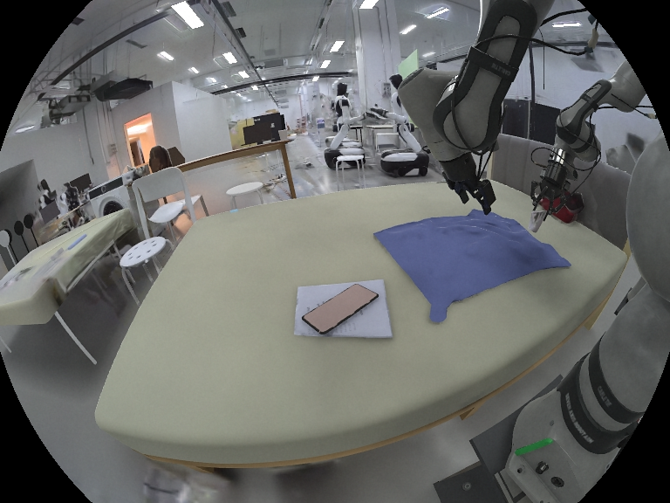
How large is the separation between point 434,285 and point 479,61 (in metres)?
0.495

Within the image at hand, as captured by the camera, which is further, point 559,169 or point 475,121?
point 559,169

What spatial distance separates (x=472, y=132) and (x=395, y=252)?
1.572 ft

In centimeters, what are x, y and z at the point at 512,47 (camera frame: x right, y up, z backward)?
(20.3, 23.3, -14.9)

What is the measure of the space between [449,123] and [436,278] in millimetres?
409

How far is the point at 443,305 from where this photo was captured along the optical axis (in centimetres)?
50.2

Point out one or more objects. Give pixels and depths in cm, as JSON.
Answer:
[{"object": "paper", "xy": [372, 327], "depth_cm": 47.0}, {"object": "blue cloth", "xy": [439, 272], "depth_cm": 59.7}, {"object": "phone", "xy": [338, 303], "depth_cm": 53.3}]

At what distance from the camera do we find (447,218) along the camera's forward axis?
90.4 cm

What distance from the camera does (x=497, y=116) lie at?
9.16 inches

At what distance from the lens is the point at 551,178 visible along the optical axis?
502 mm

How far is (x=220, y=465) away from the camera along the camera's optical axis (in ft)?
1.202

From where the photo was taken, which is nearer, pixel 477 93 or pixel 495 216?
pixel 477 93

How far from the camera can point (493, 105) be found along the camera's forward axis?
22.0cm

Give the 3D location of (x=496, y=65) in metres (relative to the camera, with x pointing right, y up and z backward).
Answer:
(0.190, 0.217, -0.176)

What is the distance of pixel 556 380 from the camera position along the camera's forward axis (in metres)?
0.261

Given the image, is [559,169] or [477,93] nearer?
[477,93]

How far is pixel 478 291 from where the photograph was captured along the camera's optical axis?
524mm

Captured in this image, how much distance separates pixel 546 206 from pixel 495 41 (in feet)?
3.960
